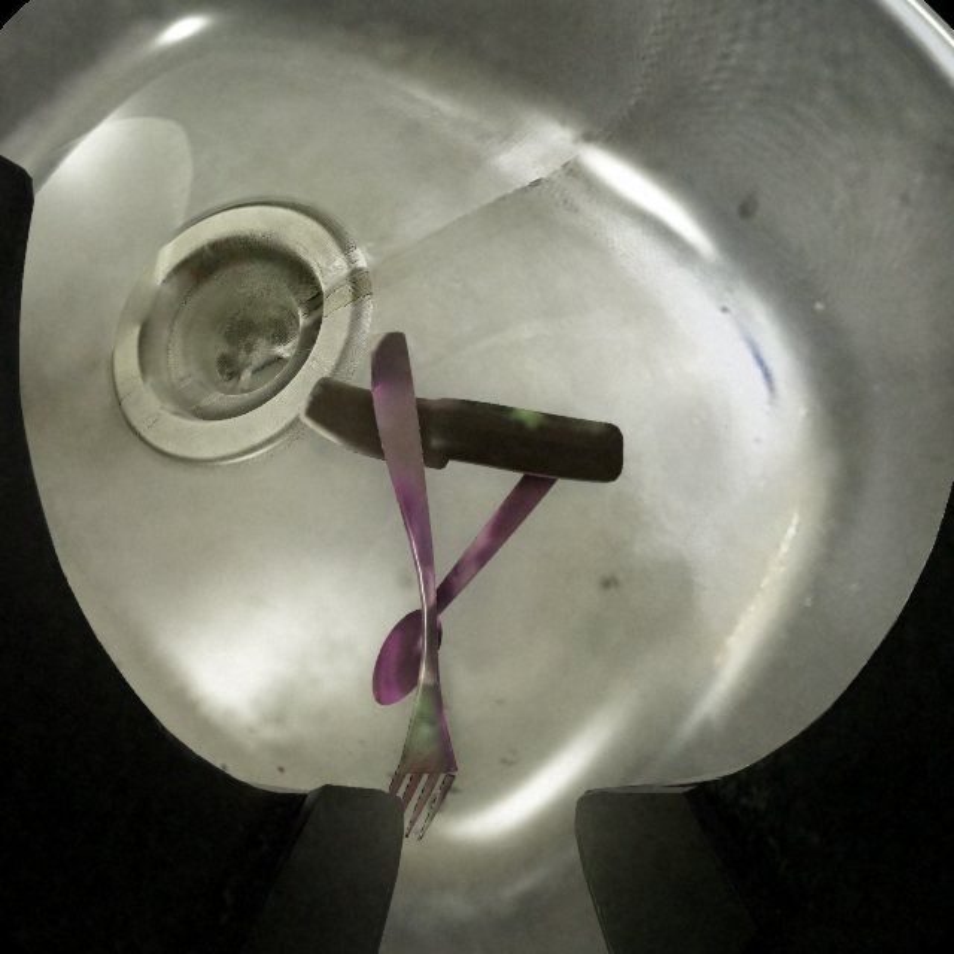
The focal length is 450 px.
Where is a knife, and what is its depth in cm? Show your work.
Pixel: (491, 446)
Edge pixels: (420, 431), (622, 449)
Size in the image = sqrt((622 - 420)^2 + (449 - 431)^2) = 203 px
Actual size ≈ 7.0 cm
Distance from the camera = focal length * actual size / size in the image = 450 * 7.0 / 203 = 15.5 cm
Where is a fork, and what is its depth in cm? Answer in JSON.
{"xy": [431, 719], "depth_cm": 14.0}
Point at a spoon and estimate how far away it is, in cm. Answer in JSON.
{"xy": [476, 561], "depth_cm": 15.2}
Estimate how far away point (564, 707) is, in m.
0.153
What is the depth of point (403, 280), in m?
0.166
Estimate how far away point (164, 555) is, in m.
0.146
